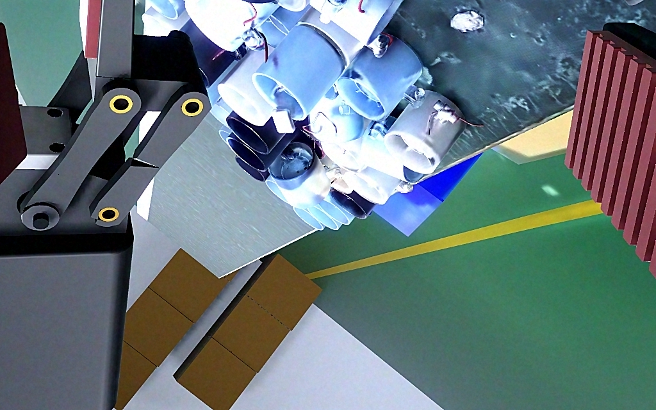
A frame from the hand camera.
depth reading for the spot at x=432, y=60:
624 mm
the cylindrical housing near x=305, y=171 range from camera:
792 mm
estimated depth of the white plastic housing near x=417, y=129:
647 mm
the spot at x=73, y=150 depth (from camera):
203 mm
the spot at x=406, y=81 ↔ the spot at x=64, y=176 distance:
458 mm
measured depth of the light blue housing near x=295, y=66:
579 mm
